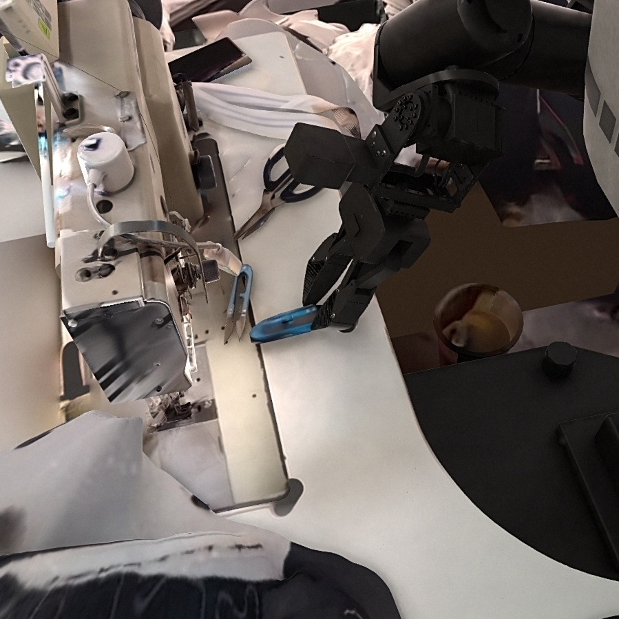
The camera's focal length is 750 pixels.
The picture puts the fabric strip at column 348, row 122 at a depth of 42.2 in.
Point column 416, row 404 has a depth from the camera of 52.5 in.
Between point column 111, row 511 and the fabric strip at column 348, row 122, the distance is 25.4 in.
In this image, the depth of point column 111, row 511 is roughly 26.1 in.
